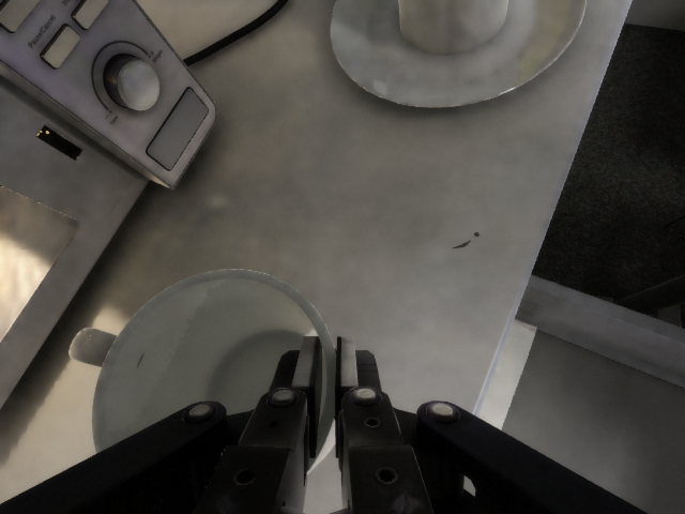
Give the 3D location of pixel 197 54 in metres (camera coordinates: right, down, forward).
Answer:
(-0.137, -0.191, 0.342)

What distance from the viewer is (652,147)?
3.644ft

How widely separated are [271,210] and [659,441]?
41.5cm

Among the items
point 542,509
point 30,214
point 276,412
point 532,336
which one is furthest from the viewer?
point 532,336

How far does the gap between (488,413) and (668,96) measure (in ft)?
4.508

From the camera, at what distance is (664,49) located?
119.8 cm

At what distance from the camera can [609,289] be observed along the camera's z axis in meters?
1.017

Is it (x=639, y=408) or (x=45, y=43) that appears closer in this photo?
(x=45, y=43)

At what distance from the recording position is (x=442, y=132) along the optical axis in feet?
0.880

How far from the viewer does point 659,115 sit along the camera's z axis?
113.6cm

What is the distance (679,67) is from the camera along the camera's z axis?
1168 mm

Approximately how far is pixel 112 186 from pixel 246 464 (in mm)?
278

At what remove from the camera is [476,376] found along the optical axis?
21.4 cm

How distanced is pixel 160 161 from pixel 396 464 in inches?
10.77

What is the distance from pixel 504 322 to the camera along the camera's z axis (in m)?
0.219

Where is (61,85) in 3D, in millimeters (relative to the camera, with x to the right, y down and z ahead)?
(-153, -94, 197)

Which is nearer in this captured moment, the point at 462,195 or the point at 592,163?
the point at 462,195
